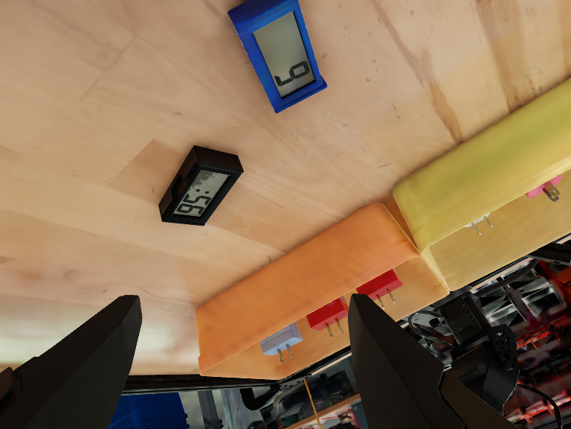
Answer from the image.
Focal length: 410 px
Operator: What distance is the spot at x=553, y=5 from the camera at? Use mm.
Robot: ~269mm
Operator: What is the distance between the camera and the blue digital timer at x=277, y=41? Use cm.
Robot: ~20.3cm
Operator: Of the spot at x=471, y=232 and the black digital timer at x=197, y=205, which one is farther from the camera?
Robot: The spot at x=471, y=232
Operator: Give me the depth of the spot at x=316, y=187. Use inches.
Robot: ~13.4in
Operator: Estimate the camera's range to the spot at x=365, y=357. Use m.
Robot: ~0.098m
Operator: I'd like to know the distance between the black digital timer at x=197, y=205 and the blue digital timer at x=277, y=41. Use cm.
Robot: ~12.7cm
